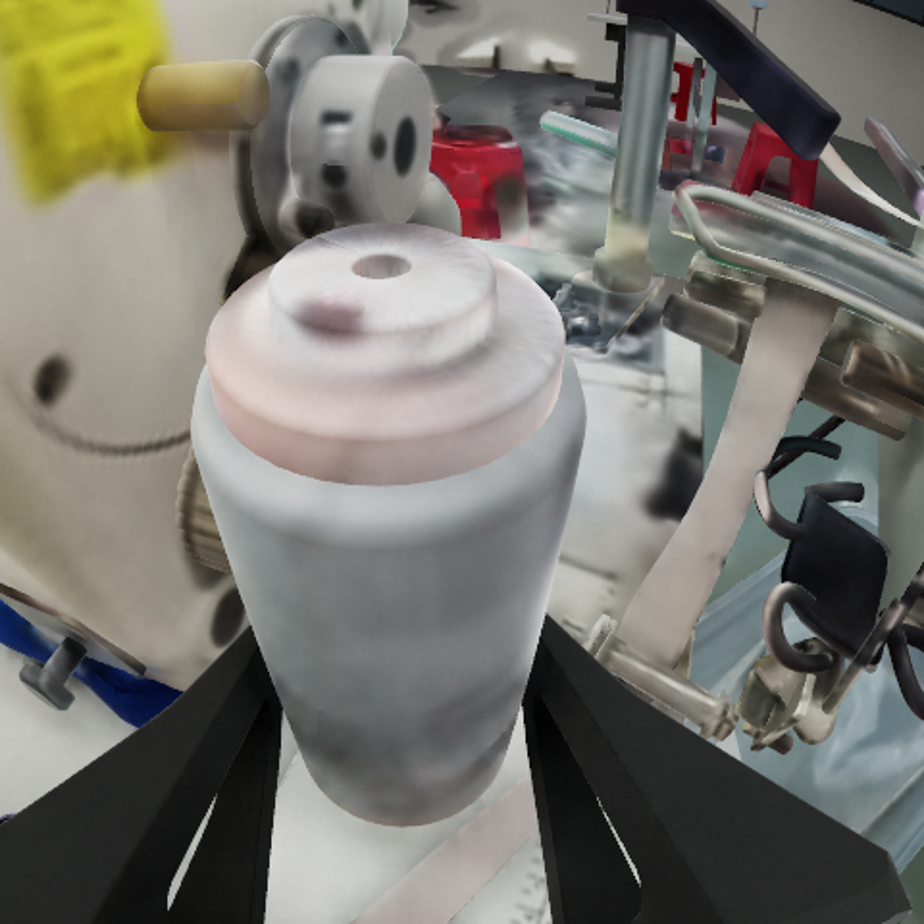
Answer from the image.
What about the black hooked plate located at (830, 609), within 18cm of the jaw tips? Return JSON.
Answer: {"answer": true}
